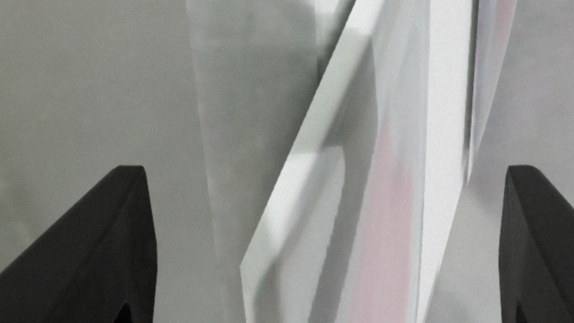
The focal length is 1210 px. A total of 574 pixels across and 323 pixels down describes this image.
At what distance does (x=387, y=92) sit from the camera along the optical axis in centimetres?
15.0

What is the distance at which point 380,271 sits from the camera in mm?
164

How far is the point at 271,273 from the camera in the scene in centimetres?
11.5

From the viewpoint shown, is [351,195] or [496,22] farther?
[496,22]

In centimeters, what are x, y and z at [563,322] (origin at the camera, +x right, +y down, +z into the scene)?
(2.2, 1.3, 9.4)

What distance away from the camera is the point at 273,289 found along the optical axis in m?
0.116

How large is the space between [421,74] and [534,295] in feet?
0.243

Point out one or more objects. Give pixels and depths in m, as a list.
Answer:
- packet (331, 217): 0.131 m

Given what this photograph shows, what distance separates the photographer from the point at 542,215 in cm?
11.0

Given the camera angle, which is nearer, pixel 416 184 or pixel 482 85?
pixel 416 184

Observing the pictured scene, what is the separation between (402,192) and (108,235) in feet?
0.229

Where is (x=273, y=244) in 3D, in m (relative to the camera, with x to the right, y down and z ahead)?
(-0.001, 0.008, 0.114)

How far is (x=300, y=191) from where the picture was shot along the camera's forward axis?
11.9cm

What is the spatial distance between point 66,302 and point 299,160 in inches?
1.21

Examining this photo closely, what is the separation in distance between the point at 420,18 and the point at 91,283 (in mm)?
79

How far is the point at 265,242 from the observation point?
112 millimetres

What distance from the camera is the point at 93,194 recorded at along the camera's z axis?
118 millimetres

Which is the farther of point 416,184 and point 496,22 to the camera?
point 496,22
